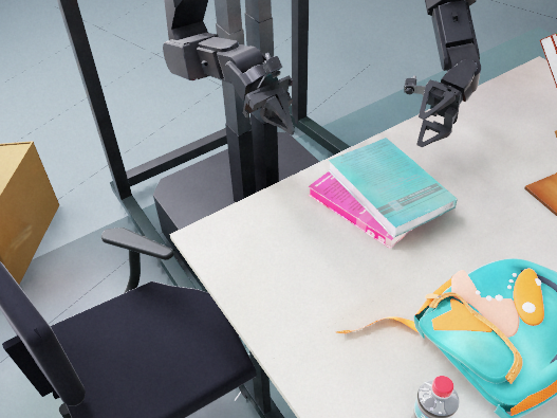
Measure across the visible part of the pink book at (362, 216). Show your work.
Real size ~ 23.9 cm
Opposite edges: (315, 181), (398, 242)
Size in pixels = sqrt((398 - 315)**2 + (242 - 181)**2) = 103 px
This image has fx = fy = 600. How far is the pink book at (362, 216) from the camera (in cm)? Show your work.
Depth = focal length * real size / size in pixels = 600 * 23.9 / 103 = 139.2 cm
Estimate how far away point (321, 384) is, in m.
1.082
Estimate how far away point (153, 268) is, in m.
2.277
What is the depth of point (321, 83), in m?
2.980
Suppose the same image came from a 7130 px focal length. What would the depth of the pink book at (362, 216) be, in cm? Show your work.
Depth = focal length * real size / size in pixels = 7130 * 23.9 / 103 = 1654.4 cm
